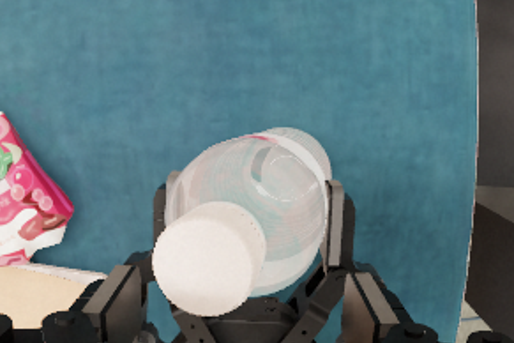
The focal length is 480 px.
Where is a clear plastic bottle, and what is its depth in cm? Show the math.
Pixel: (278, 160)
Opposite edges: (203, 152), (318, 247)
Apparent size = √((318 - 203)² + (247 - 152)²) = 149 px
True size ≈ 6.0 cm
Depth = focal length · true size / apparent size = 480 · 6.0 / 149 = 19.3 cm
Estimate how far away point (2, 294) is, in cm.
38.3
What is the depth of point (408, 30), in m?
0.34
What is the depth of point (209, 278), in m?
0.14
